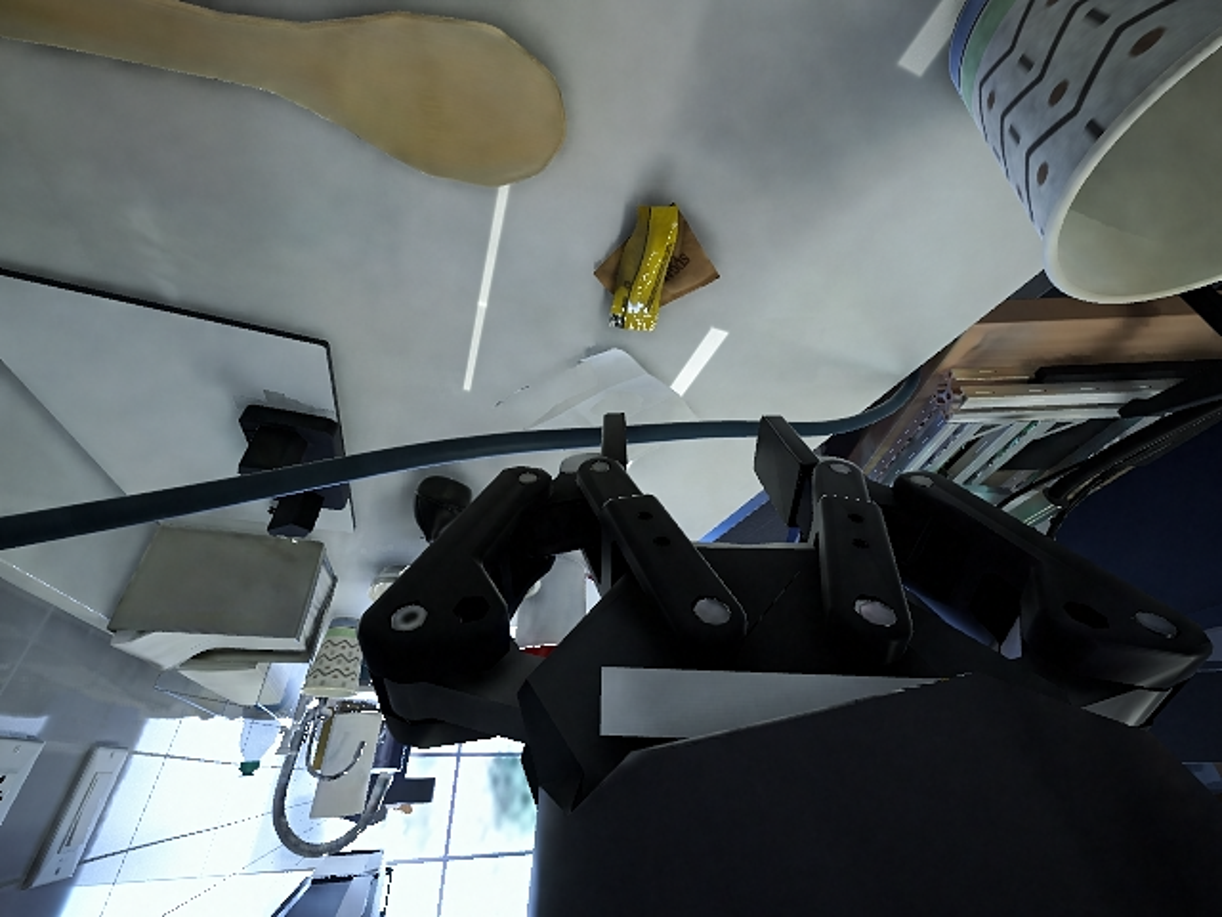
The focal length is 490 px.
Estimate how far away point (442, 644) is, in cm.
7.6
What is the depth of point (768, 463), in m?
0.16
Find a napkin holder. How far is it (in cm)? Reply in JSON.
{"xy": [235, 682], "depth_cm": 58.8}
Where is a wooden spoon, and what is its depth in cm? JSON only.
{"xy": [403, 83], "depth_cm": 19.5}
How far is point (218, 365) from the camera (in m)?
0.32
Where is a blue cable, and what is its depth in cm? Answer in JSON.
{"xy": [340, 469], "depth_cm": 15.9}
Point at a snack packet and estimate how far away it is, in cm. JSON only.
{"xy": [659, 247], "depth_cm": 24.0}
